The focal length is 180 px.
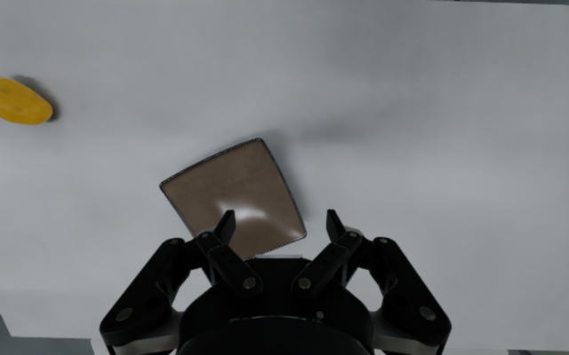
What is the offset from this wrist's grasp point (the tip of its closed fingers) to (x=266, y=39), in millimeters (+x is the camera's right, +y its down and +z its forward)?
(-29, -277, 135)

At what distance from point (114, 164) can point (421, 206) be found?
664mm

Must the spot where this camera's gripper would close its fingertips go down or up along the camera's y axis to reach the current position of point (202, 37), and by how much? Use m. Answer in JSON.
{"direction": "up", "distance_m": 0.280}

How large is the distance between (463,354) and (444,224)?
445 mm

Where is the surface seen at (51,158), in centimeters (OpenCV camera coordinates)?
(-48.3, -4.0, 37.7)

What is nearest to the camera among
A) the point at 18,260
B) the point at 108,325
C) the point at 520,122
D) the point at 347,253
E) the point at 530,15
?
the point at 108,325

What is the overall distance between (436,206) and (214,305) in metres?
0.485

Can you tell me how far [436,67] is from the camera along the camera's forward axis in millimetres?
331

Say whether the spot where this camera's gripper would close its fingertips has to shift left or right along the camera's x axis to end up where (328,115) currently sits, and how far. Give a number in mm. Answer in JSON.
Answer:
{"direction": "right", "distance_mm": 89}

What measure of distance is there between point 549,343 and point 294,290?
941 mm

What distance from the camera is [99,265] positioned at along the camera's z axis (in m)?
0.446

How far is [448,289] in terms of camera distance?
46.0cm

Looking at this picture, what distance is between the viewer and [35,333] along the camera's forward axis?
505 mm

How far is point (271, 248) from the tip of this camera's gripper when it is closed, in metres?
0.210

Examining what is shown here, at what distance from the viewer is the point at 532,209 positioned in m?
0.402

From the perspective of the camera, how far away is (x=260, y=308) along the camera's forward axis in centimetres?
8.0

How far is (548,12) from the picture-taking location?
309 mm

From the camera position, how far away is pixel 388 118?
0.354m

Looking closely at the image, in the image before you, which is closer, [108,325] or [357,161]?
[108,325]

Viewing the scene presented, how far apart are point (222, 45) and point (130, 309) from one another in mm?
383

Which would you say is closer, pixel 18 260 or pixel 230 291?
pixel 230 291

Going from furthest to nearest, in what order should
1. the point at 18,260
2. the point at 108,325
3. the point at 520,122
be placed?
the point at 18,260, the point at 520,122, the point at 108,325

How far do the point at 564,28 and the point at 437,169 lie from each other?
298 millimetres

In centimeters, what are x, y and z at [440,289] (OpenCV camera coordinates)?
(39.4, 28.4, 46.0)

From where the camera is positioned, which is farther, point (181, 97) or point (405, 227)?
point (405, 227)

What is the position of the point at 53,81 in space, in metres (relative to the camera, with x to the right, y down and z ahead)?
(-0.430, -0.180, 0.339)

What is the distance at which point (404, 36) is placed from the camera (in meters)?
0.319
